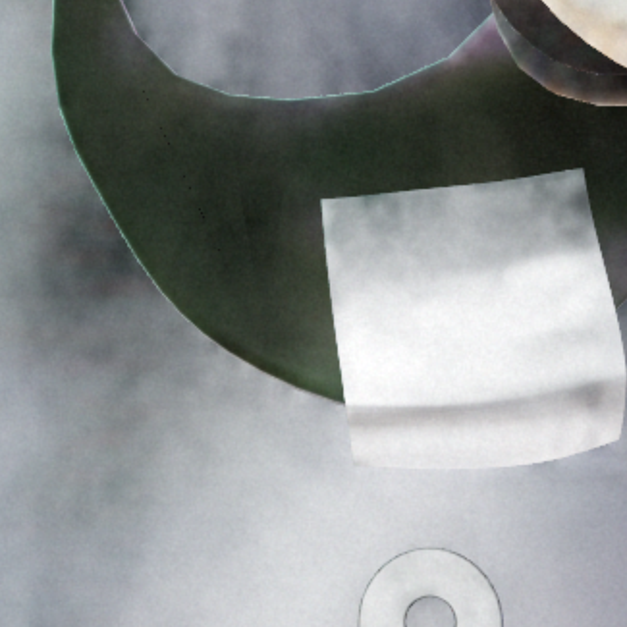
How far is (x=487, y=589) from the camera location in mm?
145

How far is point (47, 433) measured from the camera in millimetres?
158

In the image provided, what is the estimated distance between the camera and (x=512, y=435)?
148 millimetres

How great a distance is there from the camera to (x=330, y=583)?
0.150 m

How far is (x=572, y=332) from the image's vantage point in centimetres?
14.6

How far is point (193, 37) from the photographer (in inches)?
6.70

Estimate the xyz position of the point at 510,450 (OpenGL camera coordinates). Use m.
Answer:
(0.028, -0.019, -0.149)

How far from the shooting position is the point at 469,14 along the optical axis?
167 mm

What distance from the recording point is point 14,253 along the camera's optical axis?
16.5cm

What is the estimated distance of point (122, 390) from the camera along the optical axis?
15.9 centimetres

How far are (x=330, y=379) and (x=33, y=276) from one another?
4.8cm

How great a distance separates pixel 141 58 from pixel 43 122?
19 millimetres

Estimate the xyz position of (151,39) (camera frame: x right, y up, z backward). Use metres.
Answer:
(-0.025, 0.042, -0.171)

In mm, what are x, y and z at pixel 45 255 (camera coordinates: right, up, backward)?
(-39, 8, -164)
